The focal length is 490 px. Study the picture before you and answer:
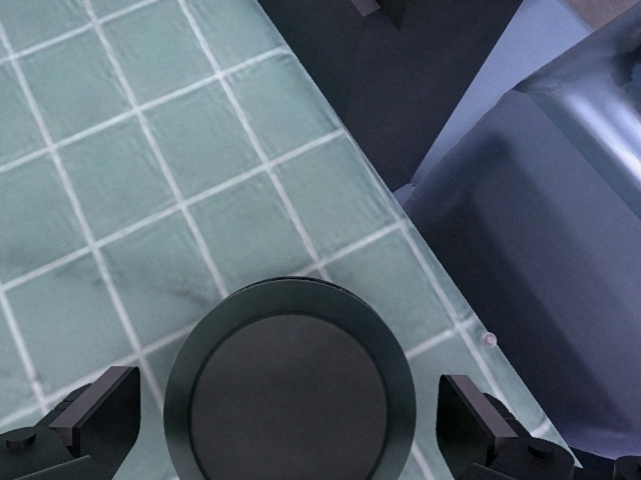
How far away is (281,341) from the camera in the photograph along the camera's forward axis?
0.122 metres

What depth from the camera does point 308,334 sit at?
0.122 meters

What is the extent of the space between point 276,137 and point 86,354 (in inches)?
4.54

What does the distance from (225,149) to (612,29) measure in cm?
24.7

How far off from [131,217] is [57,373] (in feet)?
0.215

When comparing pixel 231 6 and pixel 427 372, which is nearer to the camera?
pixel 427 372

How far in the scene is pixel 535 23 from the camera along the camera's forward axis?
742 millimetres

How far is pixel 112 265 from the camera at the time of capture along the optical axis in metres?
0.195

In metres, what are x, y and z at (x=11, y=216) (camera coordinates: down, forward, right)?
(-0.010, 0.198, -0.125)

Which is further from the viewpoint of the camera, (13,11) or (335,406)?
(13,11)

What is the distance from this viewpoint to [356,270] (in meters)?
0.199

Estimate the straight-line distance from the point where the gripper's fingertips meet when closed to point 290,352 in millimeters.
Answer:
31

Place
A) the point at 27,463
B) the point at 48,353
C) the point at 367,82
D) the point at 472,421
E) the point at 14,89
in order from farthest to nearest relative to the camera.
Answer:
the point at 367,82
the point at 14,89
the point at 48,353
the point at 472,421
the point at 27,463

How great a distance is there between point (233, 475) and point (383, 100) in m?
0.278

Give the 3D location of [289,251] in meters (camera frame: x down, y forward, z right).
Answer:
(0.005, 0.199, -0.012)

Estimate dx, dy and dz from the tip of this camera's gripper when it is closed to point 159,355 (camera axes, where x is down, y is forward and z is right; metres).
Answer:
(-0.001, 0.042, -0.053)

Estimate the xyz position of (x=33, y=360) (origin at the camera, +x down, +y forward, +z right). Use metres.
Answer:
(0.046, 0.186, -0.109)

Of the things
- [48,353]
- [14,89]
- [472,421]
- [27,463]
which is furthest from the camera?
[14,89]

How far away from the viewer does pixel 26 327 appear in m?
0.189

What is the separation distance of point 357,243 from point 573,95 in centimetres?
16.7

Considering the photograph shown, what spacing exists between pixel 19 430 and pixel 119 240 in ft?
0.368

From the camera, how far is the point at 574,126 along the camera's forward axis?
0.275 meters

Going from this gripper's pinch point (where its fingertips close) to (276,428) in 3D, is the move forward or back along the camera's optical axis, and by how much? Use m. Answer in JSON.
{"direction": "back", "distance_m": 0.029}

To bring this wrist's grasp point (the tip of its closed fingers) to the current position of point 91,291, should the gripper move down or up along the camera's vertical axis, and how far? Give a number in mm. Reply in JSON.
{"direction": "up", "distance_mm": 26}

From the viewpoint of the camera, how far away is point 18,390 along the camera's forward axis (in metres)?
0.183

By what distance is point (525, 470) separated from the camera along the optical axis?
0.090m

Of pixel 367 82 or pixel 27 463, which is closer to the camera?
pixel 27 463
